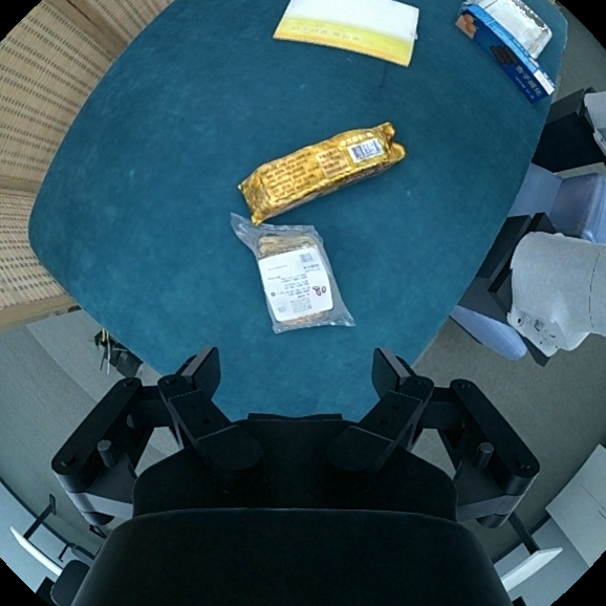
Operator: Depth to the gold wrapped snack packet @ (293,170), please. Tell me briefly.
Robot: I'd say 262 mm.
Operator: Depth to the blue long box @ (522,86), please. Tell me briefly.
Robot: I'd say 254 mm.
Operator: Depth to the wrapped pastry packet @ (300,279), please. Tell me briefly.
Robot: I'd say 277 mm.
